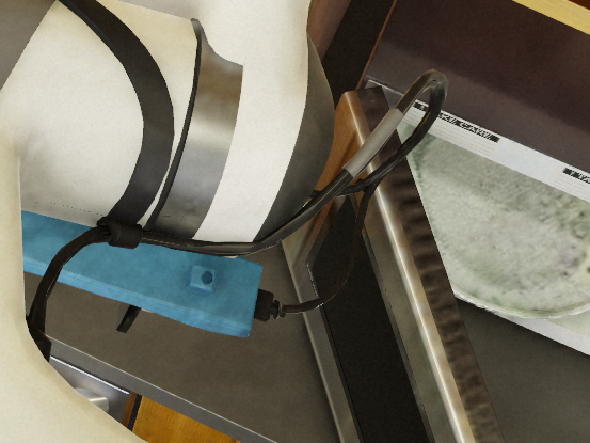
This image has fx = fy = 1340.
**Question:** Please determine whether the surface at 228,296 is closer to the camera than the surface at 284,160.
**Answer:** no

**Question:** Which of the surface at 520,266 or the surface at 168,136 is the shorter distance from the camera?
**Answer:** The surface at 168,136 is closer.

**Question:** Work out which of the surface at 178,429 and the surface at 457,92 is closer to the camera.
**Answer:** The closer one is the surface at 457,92.

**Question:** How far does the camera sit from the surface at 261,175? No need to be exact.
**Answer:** About 21 inches.

